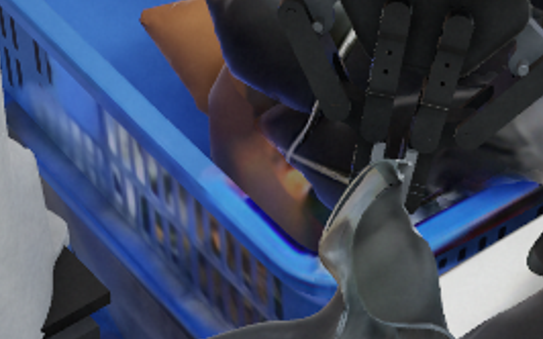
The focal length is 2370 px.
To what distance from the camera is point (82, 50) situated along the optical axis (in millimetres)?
1472

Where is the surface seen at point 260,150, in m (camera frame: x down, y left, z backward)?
(-0.012, 0.007, -1.482)

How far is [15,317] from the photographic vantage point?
1285 millimetres

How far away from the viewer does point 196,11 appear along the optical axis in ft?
5.100

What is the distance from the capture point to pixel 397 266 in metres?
0.965

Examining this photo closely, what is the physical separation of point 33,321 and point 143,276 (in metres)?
0.224

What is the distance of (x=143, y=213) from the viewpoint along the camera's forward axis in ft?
5.005

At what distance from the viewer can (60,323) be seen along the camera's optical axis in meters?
1.316

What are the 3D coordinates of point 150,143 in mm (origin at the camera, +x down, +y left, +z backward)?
(-15, 73, -1419)

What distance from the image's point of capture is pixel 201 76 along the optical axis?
154.1 cm

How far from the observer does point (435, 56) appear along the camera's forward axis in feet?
3.298

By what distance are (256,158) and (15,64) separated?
0.212 meters

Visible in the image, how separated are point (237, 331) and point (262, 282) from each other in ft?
1.251

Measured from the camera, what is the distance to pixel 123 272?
1.599m

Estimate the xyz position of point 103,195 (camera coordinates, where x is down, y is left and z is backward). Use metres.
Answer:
(0.017, 0.112, -1.568)
